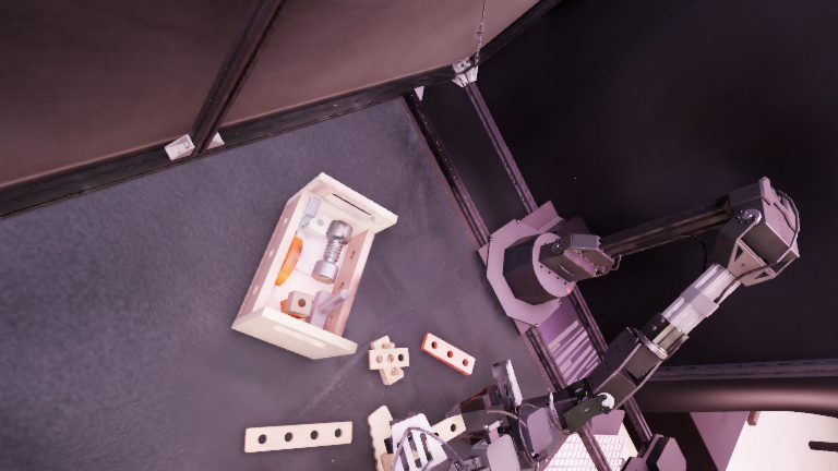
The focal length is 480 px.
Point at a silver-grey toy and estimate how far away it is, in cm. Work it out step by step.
Location: (336, 228)
Endpoints: (321, 282), (343, 221)
Apparent size = √((343 - 321)² + (282 - 221)²) = 65 px
Actual size ≈ 9.4 cm
Depth = focal length × actual size / apparent size = 480 × 9.4 / 65 = 69.4 cm
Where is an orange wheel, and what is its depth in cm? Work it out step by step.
Location: (292, 249)
Endpoints: (280, 285), (300, 237)
Apparent size = √((300 - 280)² + (285 - 237)²) = 52 px
Actual size ≈ 6.8 cm
Depth = focal length × actual size / apparent size = 480 × 6.8 / 52 = 62.8 cm
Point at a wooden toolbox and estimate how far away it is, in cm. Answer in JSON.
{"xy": [266, 327], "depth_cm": 58.4}
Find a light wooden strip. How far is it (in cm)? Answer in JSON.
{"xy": [441, 431], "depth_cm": 71.6}
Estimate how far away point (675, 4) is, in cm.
71.9
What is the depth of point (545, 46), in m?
0.891
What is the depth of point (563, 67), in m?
0.880
